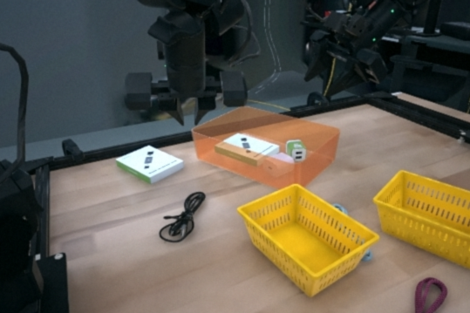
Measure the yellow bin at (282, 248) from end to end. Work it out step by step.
True size ≈ 14.8 cm
Edge pixels: (268, 195), (349, 271)
Size in pixels = sqrt((349 - 268)^2 + (271 - 195)^2) = 111 px
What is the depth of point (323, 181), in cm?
63.8
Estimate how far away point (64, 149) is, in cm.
72.7
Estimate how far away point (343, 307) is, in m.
0.397
